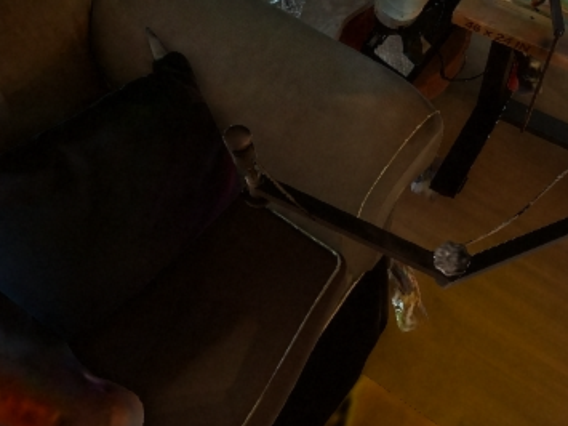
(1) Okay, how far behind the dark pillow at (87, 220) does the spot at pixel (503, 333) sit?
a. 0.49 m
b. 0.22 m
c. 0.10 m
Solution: a.
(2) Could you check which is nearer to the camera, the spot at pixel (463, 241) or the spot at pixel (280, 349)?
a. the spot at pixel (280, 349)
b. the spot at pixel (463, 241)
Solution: a.
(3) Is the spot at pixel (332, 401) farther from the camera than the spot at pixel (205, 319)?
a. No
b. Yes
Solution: b.
